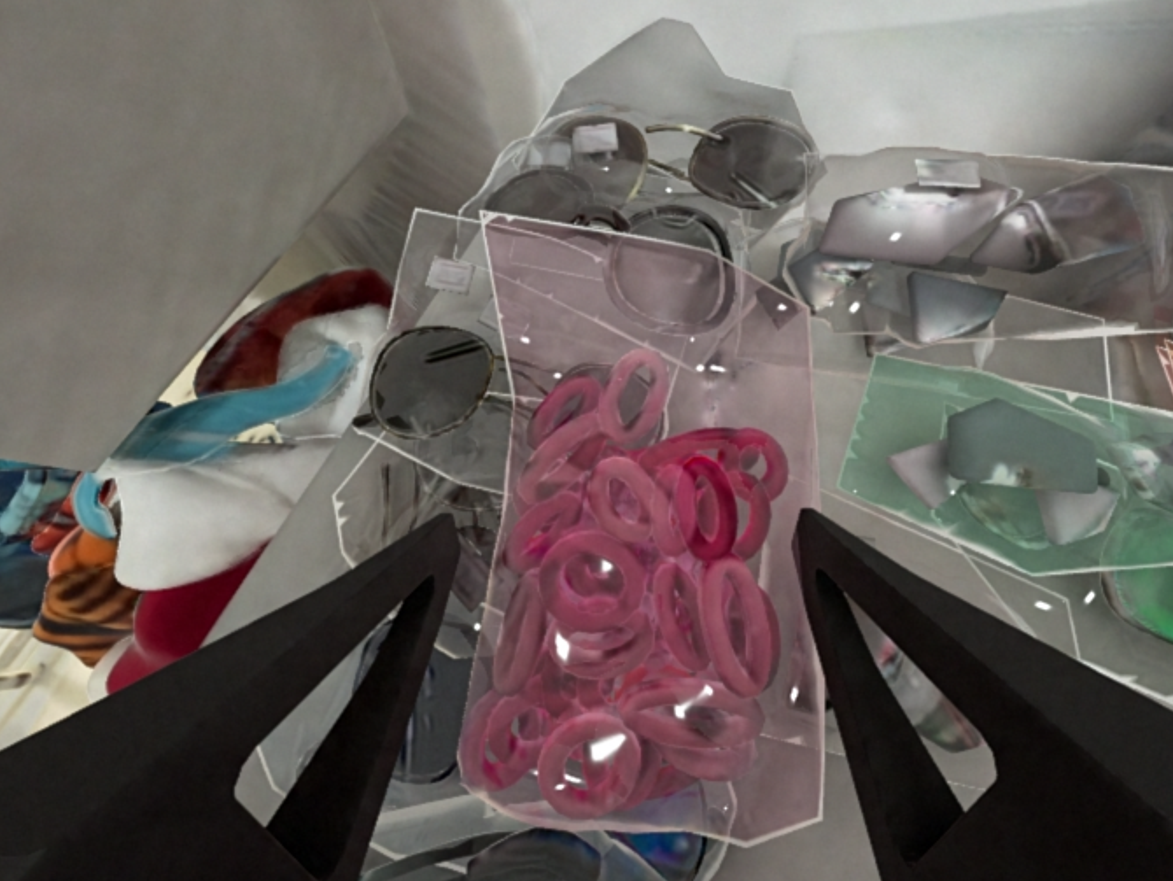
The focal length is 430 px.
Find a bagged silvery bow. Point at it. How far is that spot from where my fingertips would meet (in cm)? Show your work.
Where the fingertips would meet: at (626, 537), depth ≈ 11.3 cm
Bagged silvery bow: at (1135, 232), depth ≈ 13.4 cm
Forward = object depth − fingertip depth = 13.4 − 11.3 = 2.1 cm
Right of the fingertips ≈ 15.7 cm
Down from the fingertips ≈ -8.6 cm
Straight-line distance = √(forward² + right² + down²) = √(2.1² + 15.7² + (-8.6)²) = 18.0 cm
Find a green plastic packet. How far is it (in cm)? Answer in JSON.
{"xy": [1047, 445], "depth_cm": 13.5}
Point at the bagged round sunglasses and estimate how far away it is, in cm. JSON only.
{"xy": [748, 140], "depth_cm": 16.9}
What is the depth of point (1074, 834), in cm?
4.5
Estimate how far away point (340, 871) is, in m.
0.072
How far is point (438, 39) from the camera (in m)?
0.219
